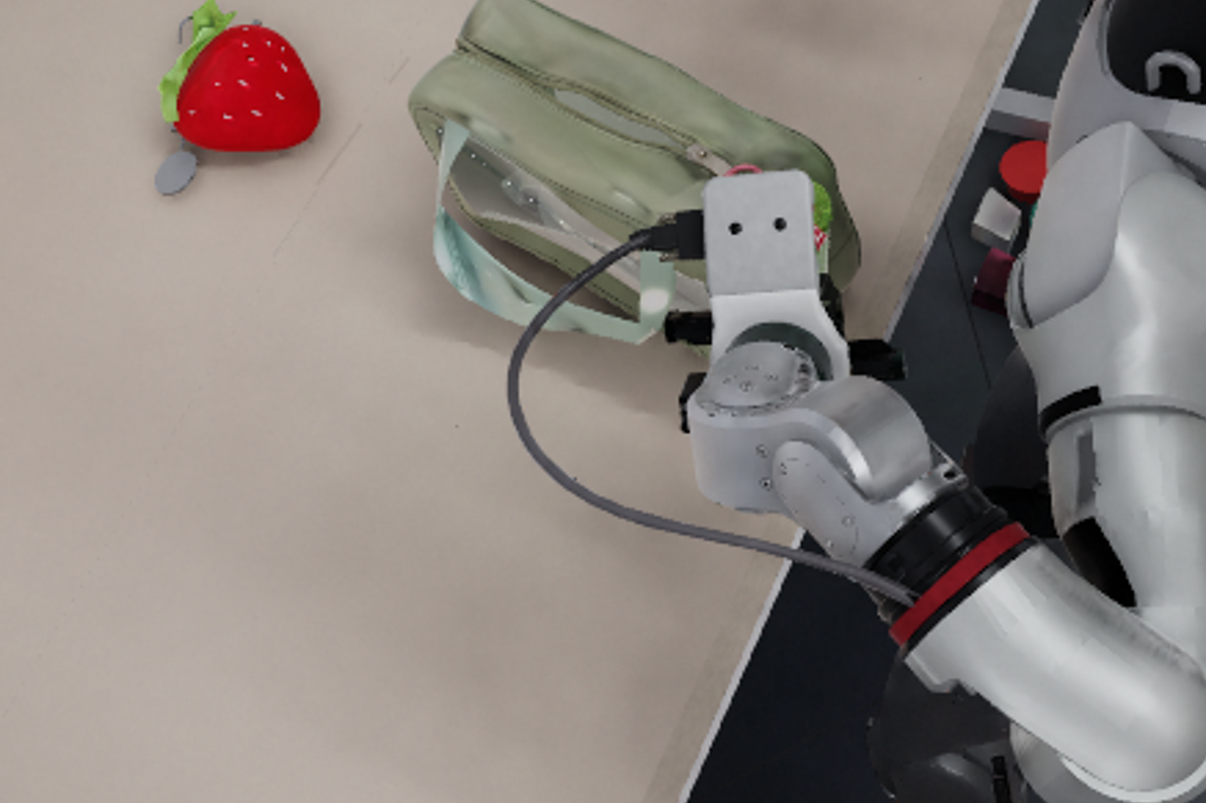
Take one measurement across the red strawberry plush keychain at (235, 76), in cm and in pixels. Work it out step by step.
True span ≈ 9.9 cm
Edge pixels: (160, 107), (297, 52)
Span in pixels = sqrt((297 - 160)^2 + (107 - 52)^2) = 148 px
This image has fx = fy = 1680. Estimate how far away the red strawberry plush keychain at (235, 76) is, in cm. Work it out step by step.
Depth = focal length * true span / span in pixels = 1680 * 9.9 / 148 = 112.4 cm
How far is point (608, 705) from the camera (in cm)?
90.4
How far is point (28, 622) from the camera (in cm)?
99.9
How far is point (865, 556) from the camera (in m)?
0.632
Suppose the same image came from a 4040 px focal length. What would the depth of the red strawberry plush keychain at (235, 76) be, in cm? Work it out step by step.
Depth = focal length * true span / span in pixels = 4040 * 9.9 / 148 = 270.2 cm
